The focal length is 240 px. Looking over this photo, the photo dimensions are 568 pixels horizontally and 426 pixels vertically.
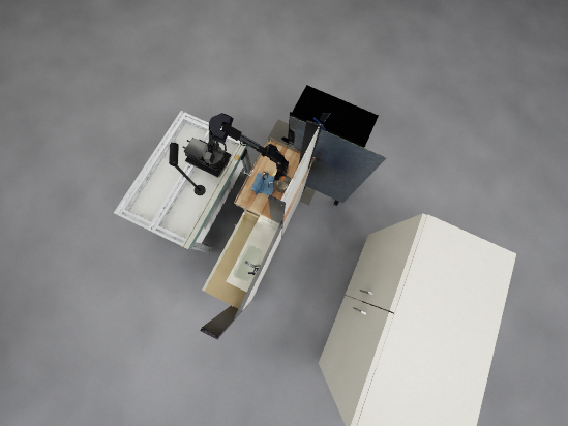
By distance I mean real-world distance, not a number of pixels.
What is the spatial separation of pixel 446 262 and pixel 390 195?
86.6cm

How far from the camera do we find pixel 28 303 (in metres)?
1.562

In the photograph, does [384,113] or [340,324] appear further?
[384,113]

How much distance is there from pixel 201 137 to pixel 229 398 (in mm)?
1535

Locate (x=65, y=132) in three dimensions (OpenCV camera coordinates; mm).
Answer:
(-1628, -598, 1835)

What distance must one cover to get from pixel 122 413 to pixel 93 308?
24.82 inches

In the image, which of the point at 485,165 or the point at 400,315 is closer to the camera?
the point at 400,315

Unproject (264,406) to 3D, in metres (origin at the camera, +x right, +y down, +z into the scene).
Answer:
(-0.117, 1.151, 1.462)

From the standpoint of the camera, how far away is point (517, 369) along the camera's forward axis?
1.538 meters

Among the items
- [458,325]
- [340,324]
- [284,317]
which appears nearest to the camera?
[458,325]

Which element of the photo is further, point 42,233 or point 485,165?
point 485,165

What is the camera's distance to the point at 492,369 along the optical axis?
60.42 inches

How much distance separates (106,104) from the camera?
1896mm

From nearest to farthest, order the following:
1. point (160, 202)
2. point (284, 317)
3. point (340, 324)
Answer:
point (160, 202)
point (340, 324)
point (284, 317)

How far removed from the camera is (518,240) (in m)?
1.728

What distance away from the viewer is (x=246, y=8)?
84.55 inches

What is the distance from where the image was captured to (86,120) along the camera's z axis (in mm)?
1862

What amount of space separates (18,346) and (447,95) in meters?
3.487

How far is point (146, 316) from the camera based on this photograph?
5.117ft

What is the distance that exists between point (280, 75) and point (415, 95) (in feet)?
3.657

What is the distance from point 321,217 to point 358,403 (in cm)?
107.6

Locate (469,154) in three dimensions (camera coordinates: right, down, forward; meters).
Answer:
(1.434, -0.453, 1.874)

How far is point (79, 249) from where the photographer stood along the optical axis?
1.644 m
